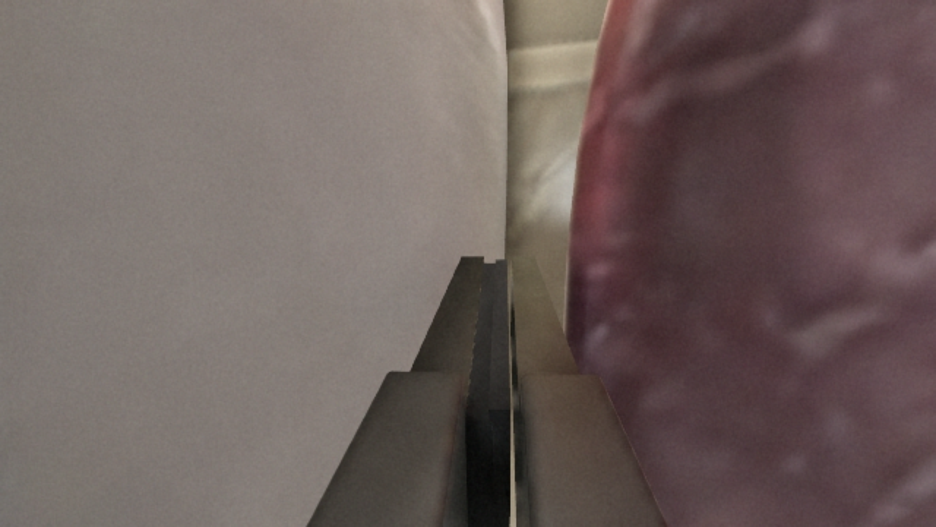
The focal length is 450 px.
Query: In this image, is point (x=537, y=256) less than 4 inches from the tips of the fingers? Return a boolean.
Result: true
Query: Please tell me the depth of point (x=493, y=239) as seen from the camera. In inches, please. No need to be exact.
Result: Roughly 5 inches.
